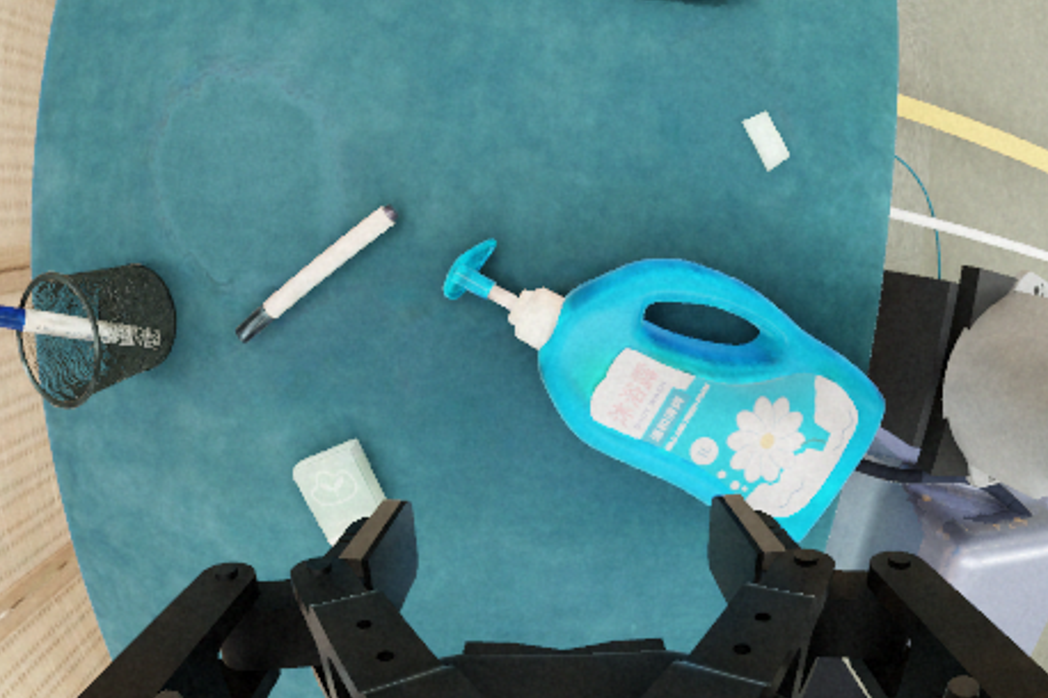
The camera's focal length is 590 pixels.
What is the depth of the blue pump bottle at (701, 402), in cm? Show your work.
Real size ~ 12.9 cm
Opposite edges: (663, 479), (757, 291)
Size in pixels = sqrt((757 - 663)**2 + (479 - 291)**2) = 210 px
Distance from the camera = focal length * real size / size in pixels = 590 * 12.9 / 210 = 36.2 cm
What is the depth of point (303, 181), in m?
0.358
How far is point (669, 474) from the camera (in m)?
0.357
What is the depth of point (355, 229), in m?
0.355
